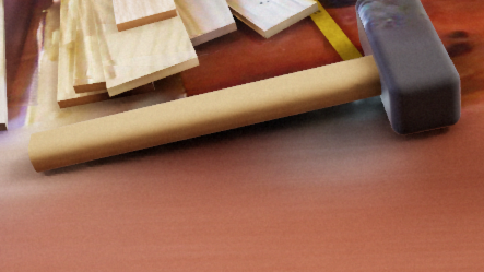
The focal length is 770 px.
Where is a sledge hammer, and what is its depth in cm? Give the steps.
Pixel: (389, 33)
Endpoints: (30, 135), (447, 52)
Size in the image = √((447 - 30)² + (135 - 52)²) = 425 px
True size ≈ 25.9 cm
Depth = focal length × true size / size in the image = 770 × 25.9 / 425 = 46.9 cm
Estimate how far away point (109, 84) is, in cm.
51.4
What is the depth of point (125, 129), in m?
0.473
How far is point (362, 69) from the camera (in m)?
0.459
